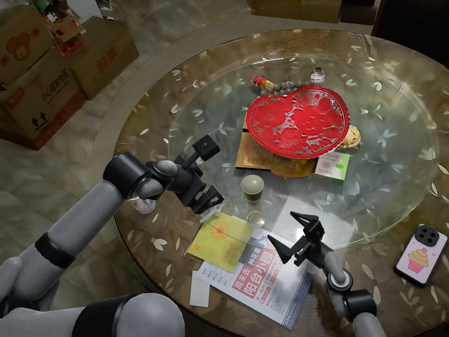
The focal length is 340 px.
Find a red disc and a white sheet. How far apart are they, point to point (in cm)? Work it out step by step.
Red disc: at (324, 112), depth ~ 109.1 cm
White sheet: at (203, 290), depth ~ 91.9 cm
Gap in the image plane ~ 63.3 cm
Depth gap = 109.1 - 91.9 = 17.2 cm
Total distance = sqrt(gap in the image plane**2 + depth gap**2) = sqrt(63.3**2 + 17.2**2) = 65.6 cm
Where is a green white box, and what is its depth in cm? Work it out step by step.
Pixel: (327, 164)
Opposite edges: (317, 163), (346, 170)
Apparent size = sqrt((346 - 317)**2 + (170 - 163)**2) = 30 px
Actual size ~ 8.6 cm
Depth = focal length * actual size / apparent size = 340 * 8.6 / 30 = 97.5 cm
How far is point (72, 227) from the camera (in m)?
0.53
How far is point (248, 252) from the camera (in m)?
0.97
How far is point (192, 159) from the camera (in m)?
0.69
